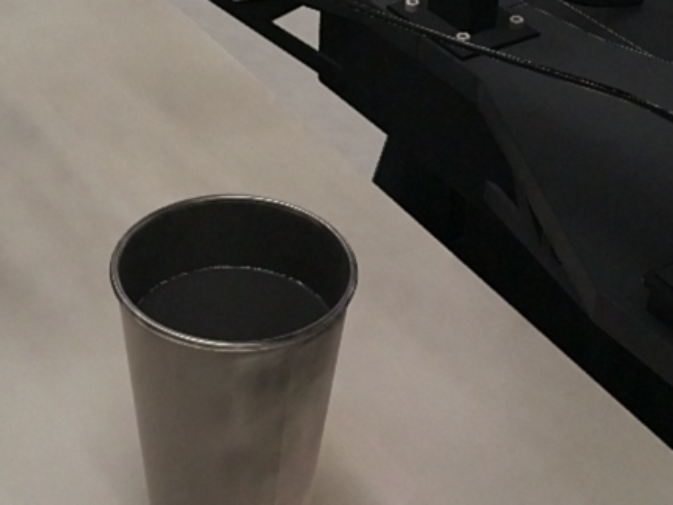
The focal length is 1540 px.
Distance of the silver metal cup near (256, 345) from the lens?
1. 52.3 cm 2. 114.9 cm
Answer: 1.
please estimate depth for point (485, 311)
1. 77.6 cm 2. 180.0 cm 3. 118.2 cm 4. 274.1 cm
Answer: 1.
Depth to point (157, 356), please.
1. 37.8 cm 2. 109.9 cm 3. 53.9 cm 4. 77.0 cm
Answer: 3.
Could you check which is nearer to the camera, point (341, 421) or point (29, 108)?
1. point (29, 108) 2. point (341, 421)
Answer: 2.
For this image, determine the depth of point (281, 187).
1. 150.2 cm 2. 48.3 cm 3. 85.2 cm 4. 265.0 cm
Answer: 3.
Could you tell me how far apart point (157, 356) and point (389, 121) really are?
1. 8.3 cm 2. 14.7 cm 3. 46.2 cm 4. 26.1 cm
Answer: 3.
